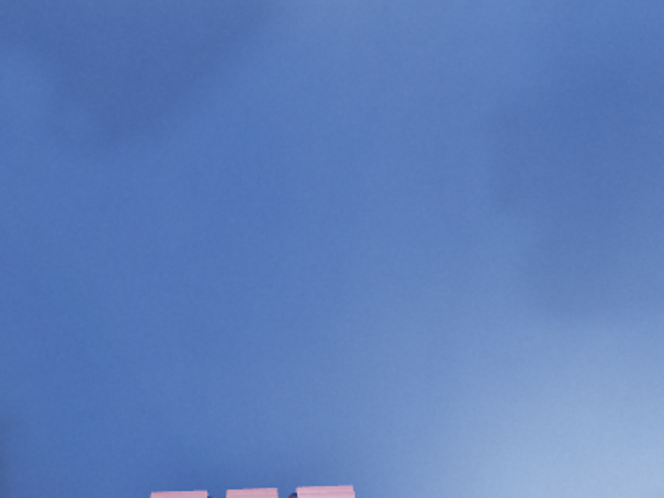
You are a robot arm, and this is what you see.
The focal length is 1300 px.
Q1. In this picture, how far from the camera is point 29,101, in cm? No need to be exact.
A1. 12 cm

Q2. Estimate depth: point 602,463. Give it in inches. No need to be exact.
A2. 5 in

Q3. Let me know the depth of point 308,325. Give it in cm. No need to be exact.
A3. 13 cm

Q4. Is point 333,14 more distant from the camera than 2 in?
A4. yes

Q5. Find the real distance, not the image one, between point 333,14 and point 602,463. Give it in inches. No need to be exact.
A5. 2 in

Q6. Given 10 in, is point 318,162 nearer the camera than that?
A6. yes

